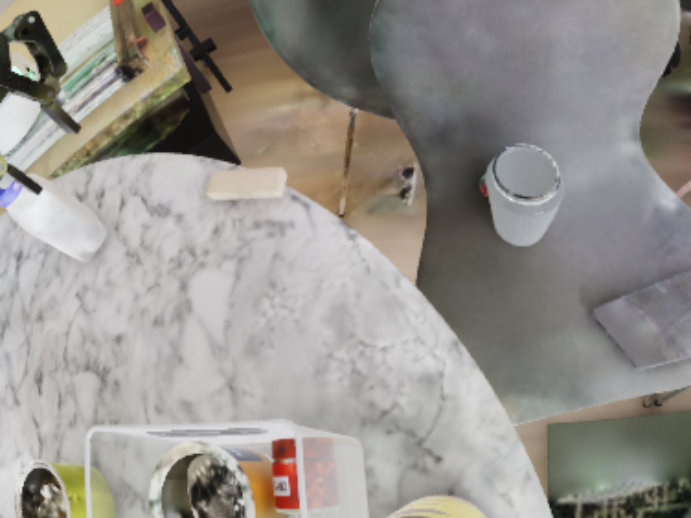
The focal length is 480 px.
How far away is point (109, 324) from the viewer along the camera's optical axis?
0.439 meters

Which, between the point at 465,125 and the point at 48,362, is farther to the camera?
the point at 465,125

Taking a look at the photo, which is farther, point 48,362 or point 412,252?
point 412,252

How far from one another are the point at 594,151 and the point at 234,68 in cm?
144.7

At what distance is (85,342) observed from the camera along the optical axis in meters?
0.441

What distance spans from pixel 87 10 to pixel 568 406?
3.914 feet

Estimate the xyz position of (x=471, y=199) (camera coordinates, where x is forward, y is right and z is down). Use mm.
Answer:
(708, 192, -93)

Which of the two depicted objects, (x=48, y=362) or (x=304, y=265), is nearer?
(x=304, y=265)

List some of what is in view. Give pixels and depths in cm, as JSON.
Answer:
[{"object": "wooden block", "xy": [228, 180], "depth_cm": 43.9}]

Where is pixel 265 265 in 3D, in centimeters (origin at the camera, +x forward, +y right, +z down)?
(40.8, -6.9, 0.5)

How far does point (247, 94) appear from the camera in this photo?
1.621m

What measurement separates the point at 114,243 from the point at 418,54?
42.5 centimetres

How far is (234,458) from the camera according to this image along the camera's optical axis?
28.7cm

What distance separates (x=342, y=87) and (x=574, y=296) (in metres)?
0.542

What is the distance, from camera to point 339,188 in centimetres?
133.4

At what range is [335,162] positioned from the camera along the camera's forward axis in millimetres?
1375

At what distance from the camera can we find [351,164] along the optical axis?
4.446 feet

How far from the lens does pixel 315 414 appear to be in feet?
1.127
